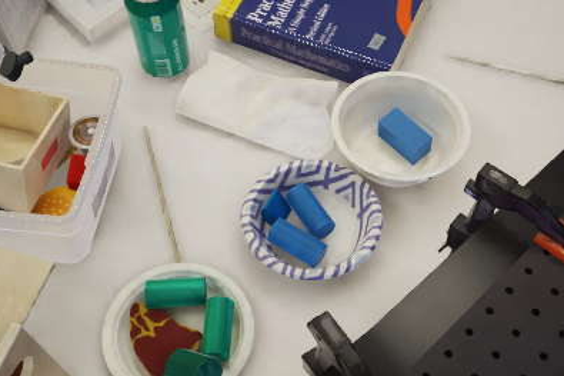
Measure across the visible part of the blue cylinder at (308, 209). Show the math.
Real size: about 6.5 cm
Endpoints: (292, 187), (327, 235)
Size in pixels = sqrt((327 - 292)^2 + (235 - 187)^2) = 59 px
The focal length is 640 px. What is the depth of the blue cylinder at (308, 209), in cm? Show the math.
Distance = focal length * real size / size in pixels = 640 * 6.5 / 59 = 70.5 cm
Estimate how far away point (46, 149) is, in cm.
67.3
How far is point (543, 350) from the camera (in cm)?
48.2
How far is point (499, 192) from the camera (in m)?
0.52
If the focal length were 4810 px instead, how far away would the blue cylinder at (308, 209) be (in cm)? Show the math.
Distance = focal length * real size / size in pixels = 4810 * 6.5 / 59 = 529.9 cm
